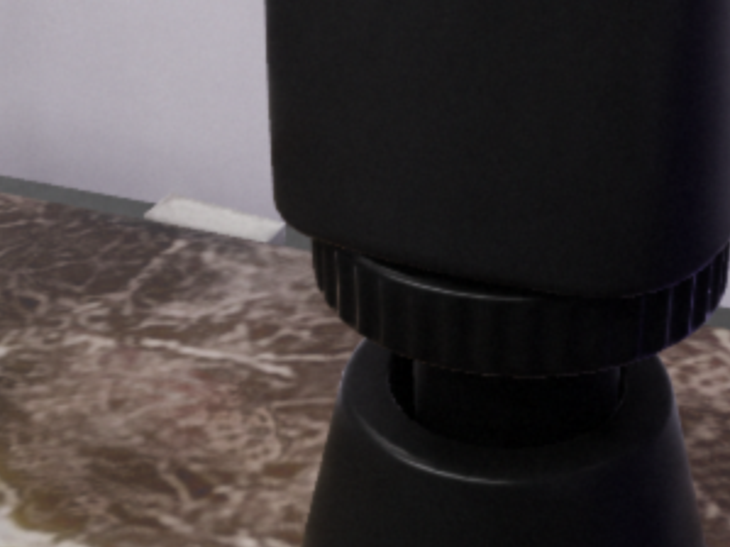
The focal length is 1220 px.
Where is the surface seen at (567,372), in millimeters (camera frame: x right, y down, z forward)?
(9, 4, 55)

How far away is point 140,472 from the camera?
1.002ft

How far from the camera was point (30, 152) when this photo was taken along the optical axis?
19.00 inches

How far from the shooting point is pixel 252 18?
1.346 ft

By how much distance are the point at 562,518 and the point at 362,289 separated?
0.052ft

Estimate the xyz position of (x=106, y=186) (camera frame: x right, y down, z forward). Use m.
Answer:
(-0.098, -0.033, 0.474)

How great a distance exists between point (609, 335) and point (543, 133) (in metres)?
0.01

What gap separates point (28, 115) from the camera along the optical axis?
47.4 centimetres

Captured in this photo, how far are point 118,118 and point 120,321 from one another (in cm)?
11.6

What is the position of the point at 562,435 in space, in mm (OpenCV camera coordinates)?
(10, 8, 63)

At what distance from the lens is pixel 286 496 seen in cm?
29.5

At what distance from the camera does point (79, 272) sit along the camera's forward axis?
39.3 cm

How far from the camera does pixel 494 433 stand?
0.207ft

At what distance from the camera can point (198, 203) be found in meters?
0.43

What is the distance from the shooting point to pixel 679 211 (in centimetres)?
5.0
